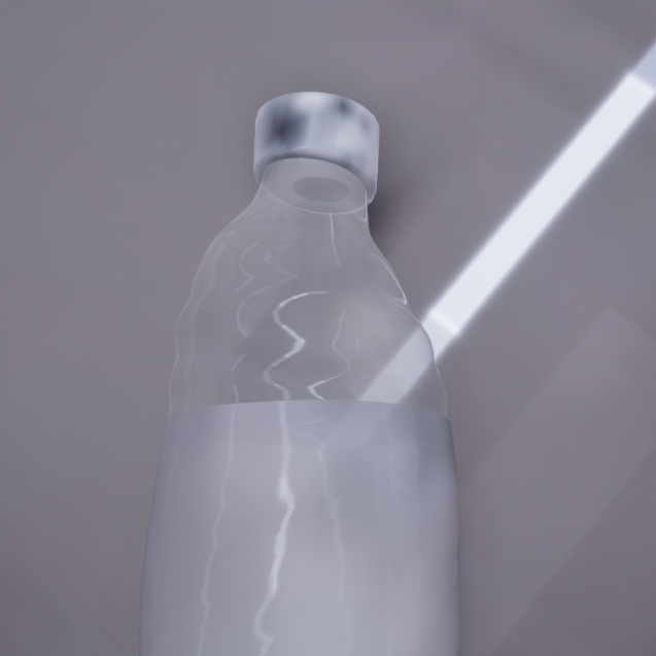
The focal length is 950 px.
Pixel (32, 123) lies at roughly 28 cm from the camera.
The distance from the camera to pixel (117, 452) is 25 cm.
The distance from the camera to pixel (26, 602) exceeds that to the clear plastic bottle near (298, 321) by 6 cm.
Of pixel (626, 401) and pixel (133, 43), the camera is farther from pixel (133, 43).
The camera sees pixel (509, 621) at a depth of 22 cm.
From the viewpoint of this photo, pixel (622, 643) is 22 cm away.
